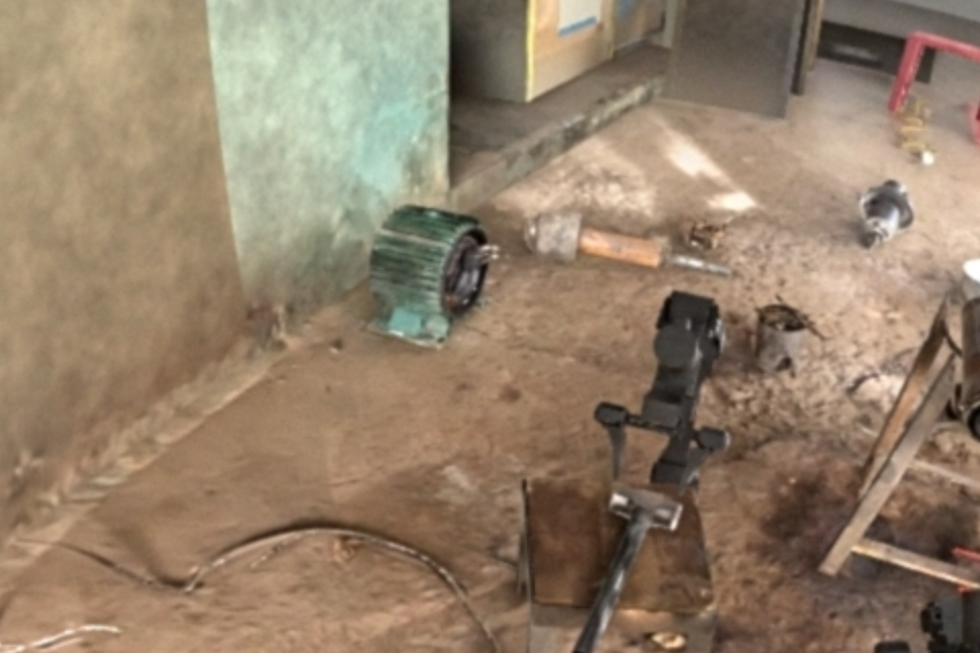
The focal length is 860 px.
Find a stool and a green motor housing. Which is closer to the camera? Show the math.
Stool: pixel (582, 533), depth ≈ 122.2 cm
Green motor housing: pixel (450, 262), depth ≈ 194.5 cm
Comparison: 122.2 < 194.5
Answer: stool
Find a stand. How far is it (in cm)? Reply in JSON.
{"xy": [872, 490], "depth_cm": 141.8}
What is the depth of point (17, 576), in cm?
140.8
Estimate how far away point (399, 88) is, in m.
2.175
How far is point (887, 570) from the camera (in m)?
1.544
